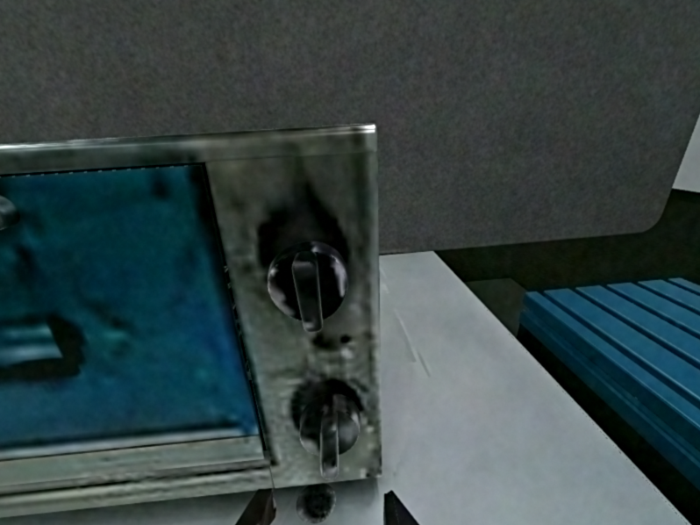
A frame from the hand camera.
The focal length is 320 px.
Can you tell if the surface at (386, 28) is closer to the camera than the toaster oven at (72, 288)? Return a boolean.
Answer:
False
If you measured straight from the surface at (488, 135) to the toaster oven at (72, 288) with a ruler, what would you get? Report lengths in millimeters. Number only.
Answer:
552
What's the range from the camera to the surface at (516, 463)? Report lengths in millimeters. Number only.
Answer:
203
